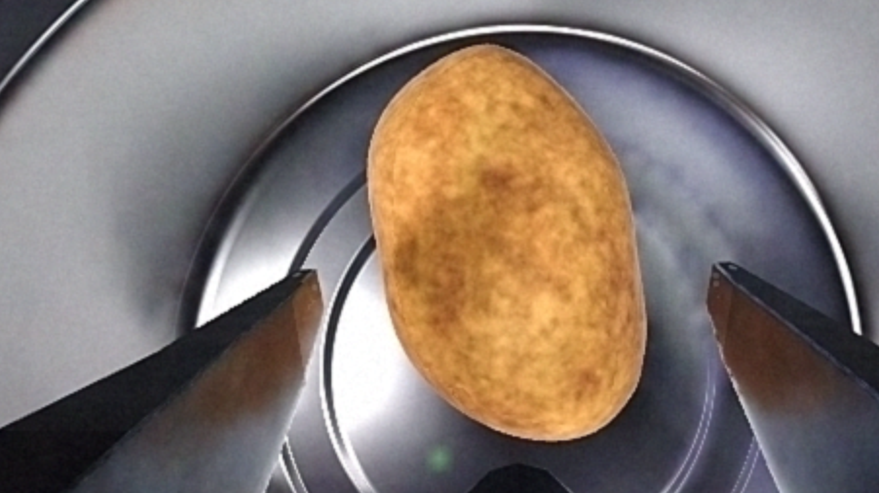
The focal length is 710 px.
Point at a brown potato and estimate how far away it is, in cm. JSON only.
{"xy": [560, 340], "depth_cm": 14.5}
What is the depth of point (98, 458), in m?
0.07
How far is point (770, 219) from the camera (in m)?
0.20
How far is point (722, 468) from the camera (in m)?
0.19
